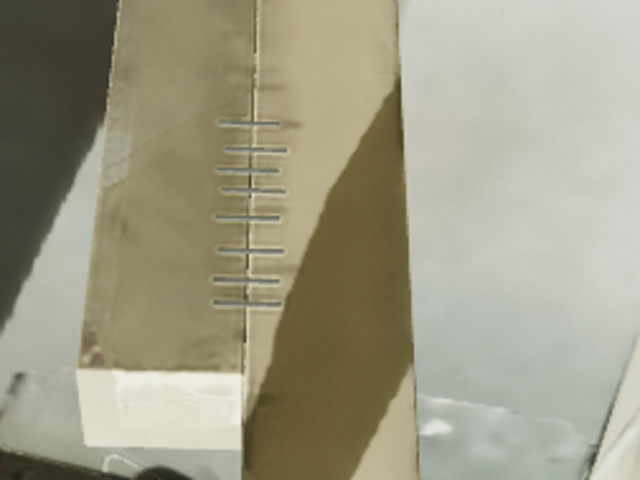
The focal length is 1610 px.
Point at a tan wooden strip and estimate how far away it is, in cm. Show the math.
Pixel: (234, 181)
Edge pixels: (96, 194), (406, 180)
Apparent size = sqrt((406 - 96)^2 + (194 - 180)^2) = 310 px
Physical size: about 4.8 cm
Distance = focal length * physical size / apparent size = 1610 * 4.8 / 310 = 24.9 cm
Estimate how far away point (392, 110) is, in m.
0.26
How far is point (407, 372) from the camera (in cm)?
22.8
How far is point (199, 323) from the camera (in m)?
0.23
